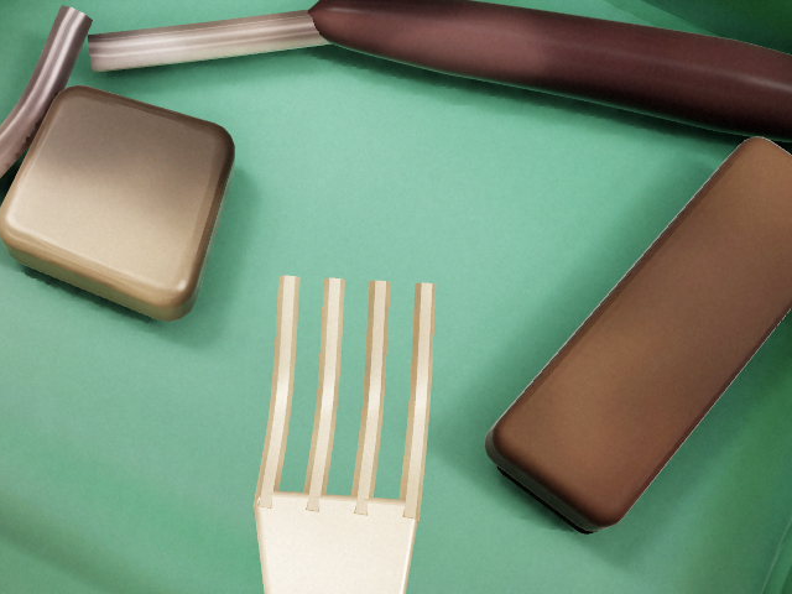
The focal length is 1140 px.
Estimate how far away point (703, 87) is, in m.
0.324
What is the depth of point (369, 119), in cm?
33.8
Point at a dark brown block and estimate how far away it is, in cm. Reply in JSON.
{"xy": [636, 392], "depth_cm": 29.2}
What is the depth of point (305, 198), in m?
0.329
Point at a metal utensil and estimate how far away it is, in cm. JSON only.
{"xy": [361, 545], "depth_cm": 16.1}
